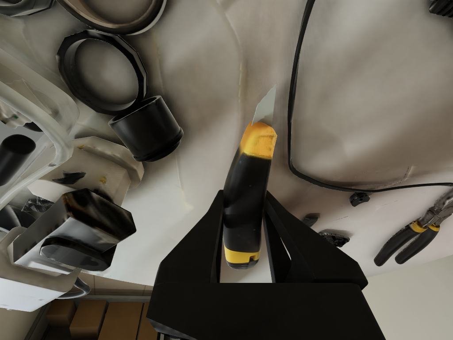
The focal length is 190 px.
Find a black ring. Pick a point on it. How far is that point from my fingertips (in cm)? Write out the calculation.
Where the fingertips would meet: pixel (242, 195), depth ≈ 14.4 cm
Black ring: pixel (97, 106), depth ≈ 10.9 cm
Forward = object depth - fingertip depth = 10.9 - 14.4 = -3.5 cm
Right of the fingertips ≈ -8.5 cm
Down from the fingertips ≈ -5.5 cm
Distance = √(forward² + right² + down²) = √((-3.5)² + (-8.5)² + (-5.5)²) = 10.7 cm
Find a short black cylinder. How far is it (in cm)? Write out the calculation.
Pixel: (142, 138)
Edges: (125, 145), (172, 115)
Apparent size = √((172 - 125)² + (145 - 115)²) = 56 px
Real size ≈ 3.0 cm
Distance from the camera = focal length · real size / apparent size = 190 · 3.0 / 56 = 10.2 cm
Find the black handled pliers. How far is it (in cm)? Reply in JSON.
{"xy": [422, 225], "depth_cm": 23.3}
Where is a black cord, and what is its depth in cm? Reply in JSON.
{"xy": [302, 29], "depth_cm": 9.2}
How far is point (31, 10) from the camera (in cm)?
8.4
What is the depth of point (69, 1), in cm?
7.5
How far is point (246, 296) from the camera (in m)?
0.062
